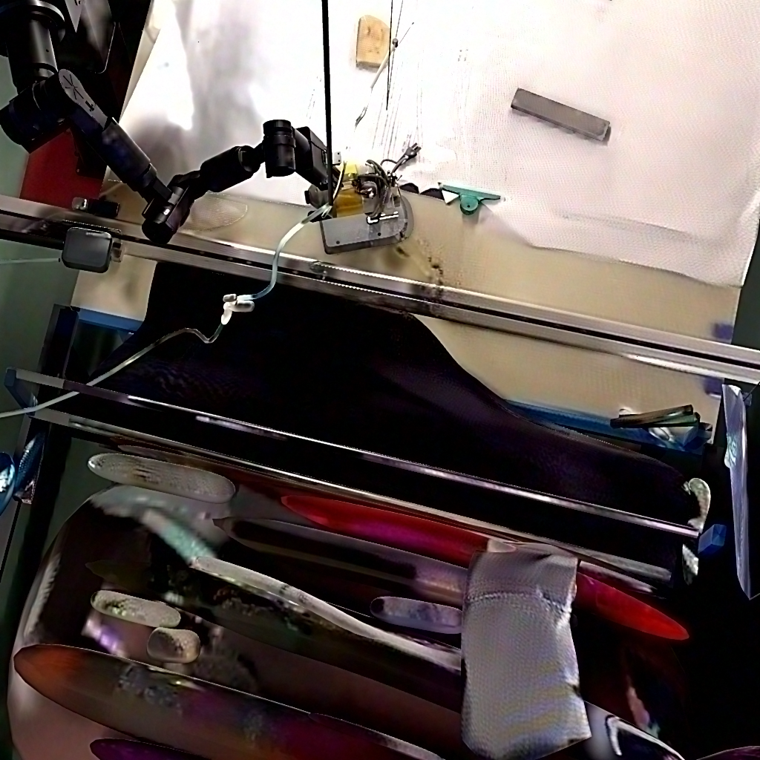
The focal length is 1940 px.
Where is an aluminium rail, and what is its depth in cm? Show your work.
Location: (596, 332)
Edge pixels: (516, 334), (522, 302)
Apparent size = sqrt((522 - 516)**2 + (334 - 302)**2) = 33 px
Real size ~ 7.9 cm
Depth = focal length * real size / apparent size = 1940 * 7.9 / 33 = 464.4 cm
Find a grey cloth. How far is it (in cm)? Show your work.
Location: (500, 600)
Edge pixels: (461, 650), (575, 650)
Apparent size = 575 - 461 = 114 px
Real size ~ 23.5 cm
Depth = focal length * real size / apparent size = 1940 * 23.5 / 114 = 399.9 cm
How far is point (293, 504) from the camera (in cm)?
419.8
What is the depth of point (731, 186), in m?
4.578
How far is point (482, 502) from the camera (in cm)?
436.0
